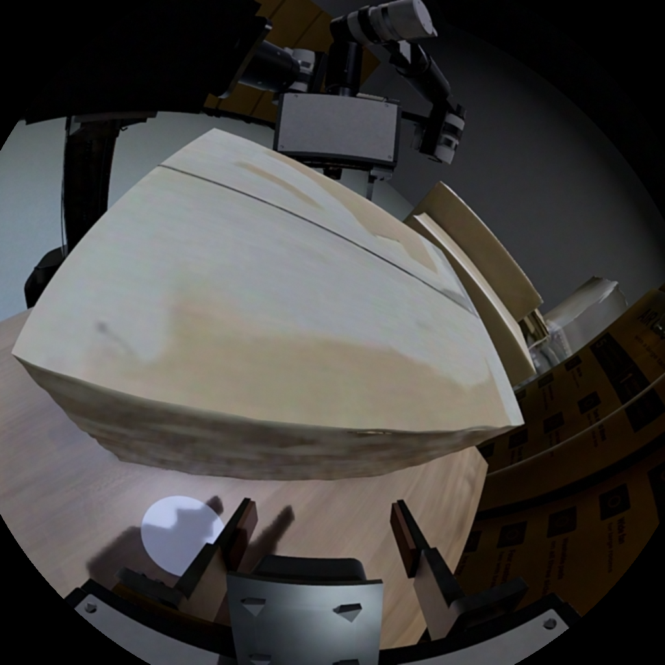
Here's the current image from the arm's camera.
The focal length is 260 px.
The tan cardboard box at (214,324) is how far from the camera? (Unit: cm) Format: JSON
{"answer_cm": 7.0}
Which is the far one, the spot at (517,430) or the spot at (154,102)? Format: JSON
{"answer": "spot at (517,430)"}
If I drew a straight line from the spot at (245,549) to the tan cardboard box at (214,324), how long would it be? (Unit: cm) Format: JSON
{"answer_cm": 11.0}
